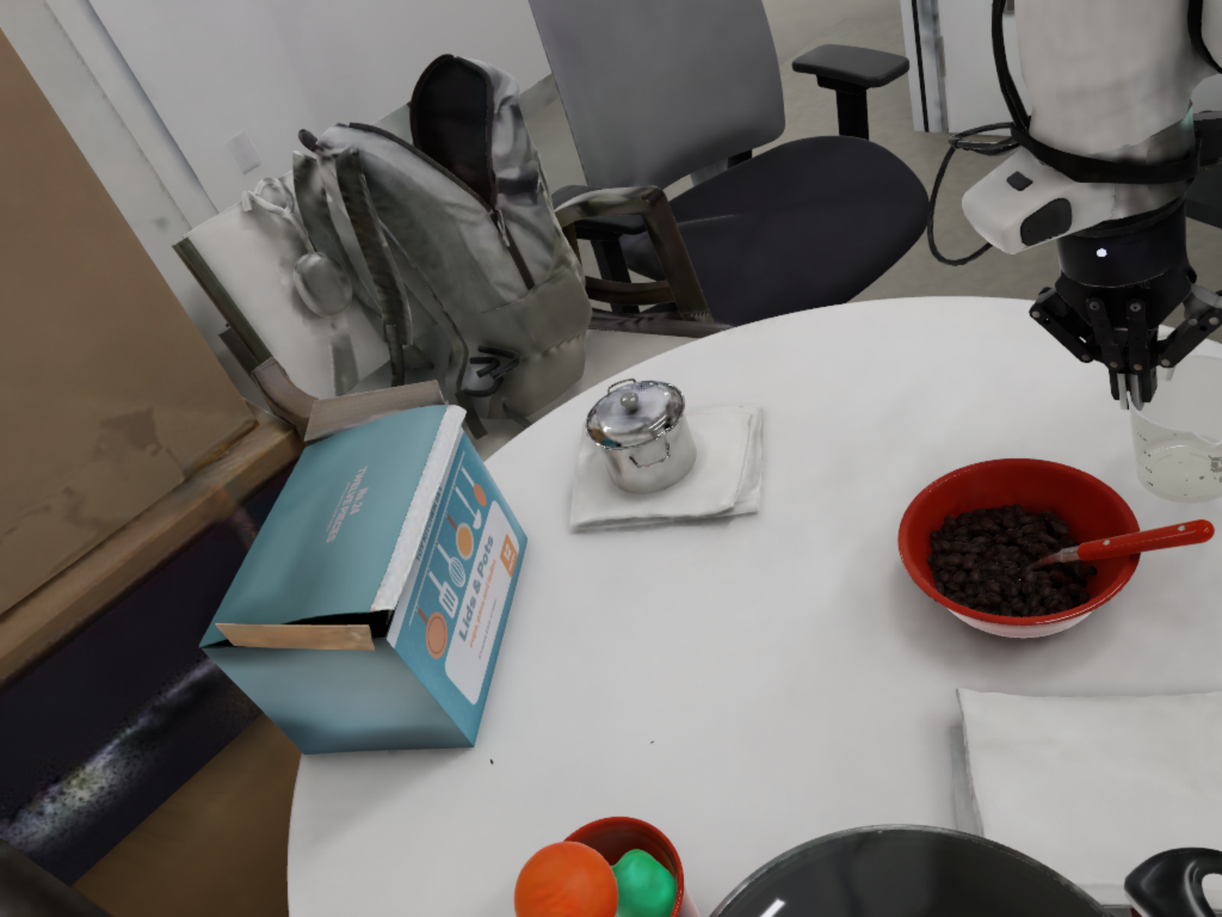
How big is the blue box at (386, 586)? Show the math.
True size ~ 30.1 cm
Edge pixels: (308, 754), (462, 428)
Size in pixels = sqrt((462 - 308)**2 + (754 - 428)**2) = 361 px
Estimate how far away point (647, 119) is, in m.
1.779
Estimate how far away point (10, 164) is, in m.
0.957
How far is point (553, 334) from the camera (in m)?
1.398
